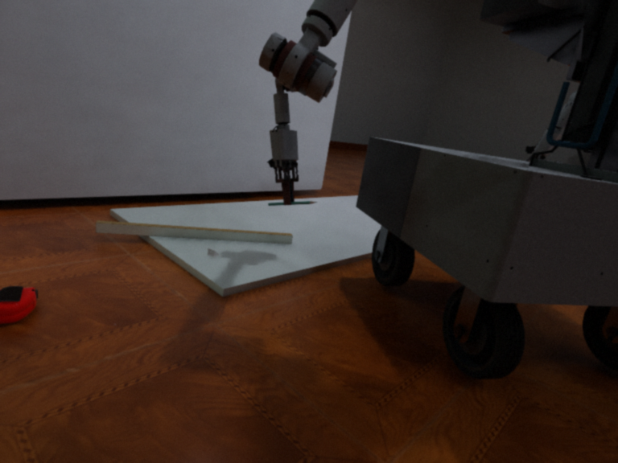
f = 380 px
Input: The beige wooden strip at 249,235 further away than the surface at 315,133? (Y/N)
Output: N
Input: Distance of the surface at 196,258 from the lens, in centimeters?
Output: roughly 99.9 cm
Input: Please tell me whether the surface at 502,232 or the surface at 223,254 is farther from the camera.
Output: the surface at 223,254
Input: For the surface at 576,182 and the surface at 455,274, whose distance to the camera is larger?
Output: the surface at 455,274
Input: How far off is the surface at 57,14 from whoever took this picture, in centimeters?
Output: roughly 112.1 cm
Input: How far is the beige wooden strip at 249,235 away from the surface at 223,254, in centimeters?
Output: roughly 14.6 cm
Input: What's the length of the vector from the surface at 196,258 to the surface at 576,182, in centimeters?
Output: roughly 82.5 cm
